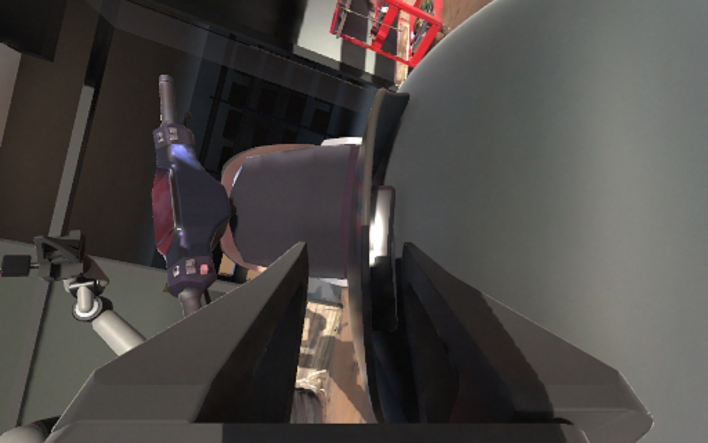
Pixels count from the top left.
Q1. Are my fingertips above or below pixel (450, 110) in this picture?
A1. below

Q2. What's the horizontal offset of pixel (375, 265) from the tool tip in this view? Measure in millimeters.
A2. right: 12 mm

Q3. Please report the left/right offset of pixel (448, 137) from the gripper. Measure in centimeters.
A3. right: 4 cm

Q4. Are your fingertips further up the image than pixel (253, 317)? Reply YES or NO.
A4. YES

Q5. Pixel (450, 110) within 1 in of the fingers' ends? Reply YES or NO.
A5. NO

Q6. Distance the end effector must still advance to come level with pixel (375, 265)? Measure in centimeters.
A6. 5 cm

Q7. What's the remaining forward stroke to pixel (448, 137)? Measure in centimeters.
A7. 5 cm

